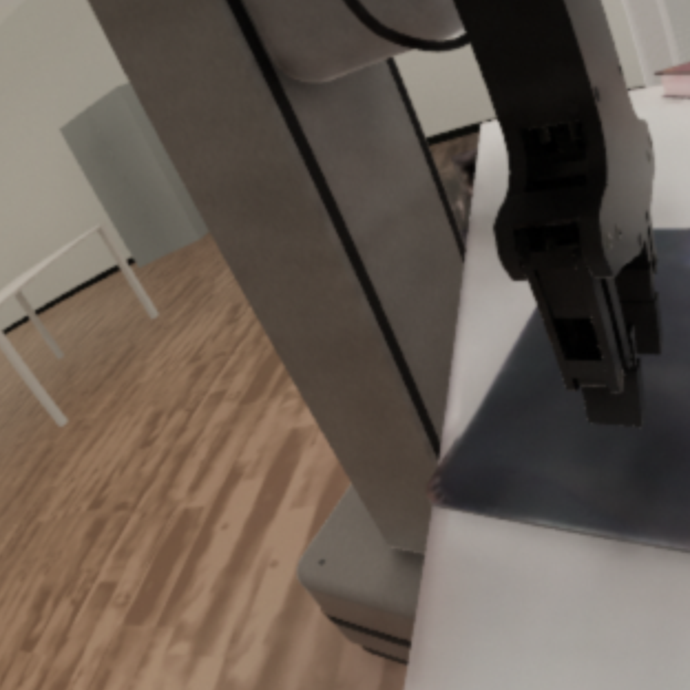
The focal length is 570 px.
From where the camera stands, is the spot at x=556, y=421 or the spot at x=560, y=100 closer? The spot at x=560, y=100.
Determine whether the spot at x=684, y=536 or the spot at x=436, y=332 is closer to the camera. The spot at x=684, y=536.
Say the depth of the spot at x=390, y=23. No need to be exact. Spell it out. Thirty-six centimetres.
camera to the spot at x=357, y=377 distance pls
No need to be exact. Spell it out. Sixty centimetres.
distance from camera to the spot at x=454, y=445? No need to be exact. Spell it out. Twenty-five centimetres.
Judging from the image, how far is the spot at x=390, y=23 from the spot at x=560, y=100? No need to be exact. Spell it out. Thirty centimetres.
Work out how far the spot at x=684, y=536 is from the spot at x=556, y=421. No need to be exact. Spell it out. Eight centimetres.
